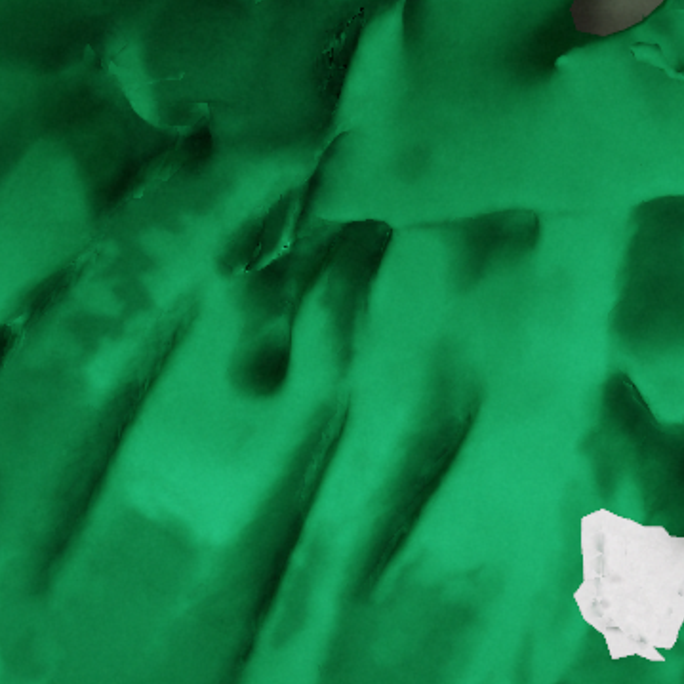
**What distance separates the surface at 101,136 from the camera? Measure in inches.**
7.9 in

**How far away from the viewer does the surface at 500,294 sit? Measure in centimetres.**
21.8 cm

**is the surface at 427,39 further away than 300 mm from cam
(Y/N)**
N

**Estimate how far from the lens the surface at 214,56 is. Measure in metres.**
0.188 m

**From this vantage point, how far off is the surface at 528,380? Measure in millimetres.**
221 mm

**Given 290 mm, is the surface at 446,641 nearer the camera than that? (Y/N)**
Y

